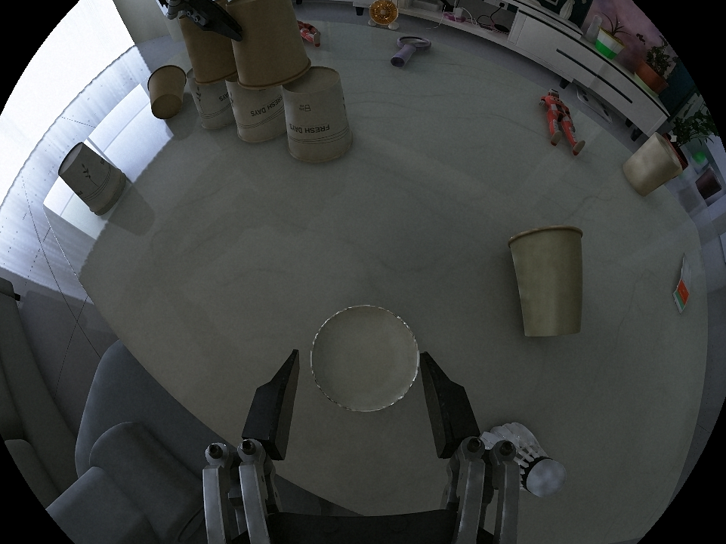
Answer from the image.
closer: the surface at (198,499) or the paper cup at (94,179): the paper cup at (94,179)
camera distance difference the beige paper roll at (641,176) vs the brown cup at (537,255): 8.1 cm
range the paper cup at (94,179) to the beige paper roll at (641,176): 81.8 cm
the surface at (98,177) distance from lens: 20.9 cm
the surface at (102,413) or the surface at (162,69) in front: the surface at (162,69)
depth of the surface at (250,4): 11.2 cm
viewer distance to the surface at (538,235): 17.7 cm
